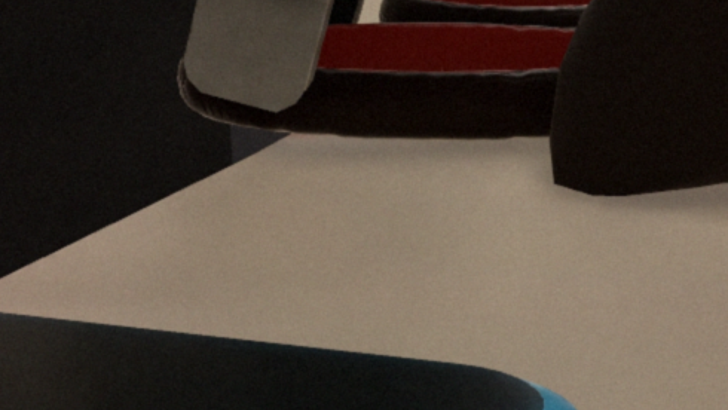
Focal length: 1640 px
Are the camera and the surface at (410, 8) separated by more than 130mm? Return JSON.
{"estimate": true}

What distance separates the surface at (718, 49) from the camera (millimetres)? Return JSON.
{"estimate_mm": 222}

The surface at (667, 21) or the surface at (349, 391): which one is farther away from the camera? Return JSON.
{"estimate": "surface at (667, 21)"}

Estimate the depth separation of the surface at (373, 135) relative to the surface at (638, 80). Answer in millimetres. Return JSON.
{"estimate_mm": 34}

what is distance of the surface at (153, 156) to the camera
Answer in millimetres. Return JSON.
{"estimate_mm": 694}

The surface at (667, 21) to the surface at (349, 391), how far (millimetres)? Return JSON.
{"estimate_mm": 130}

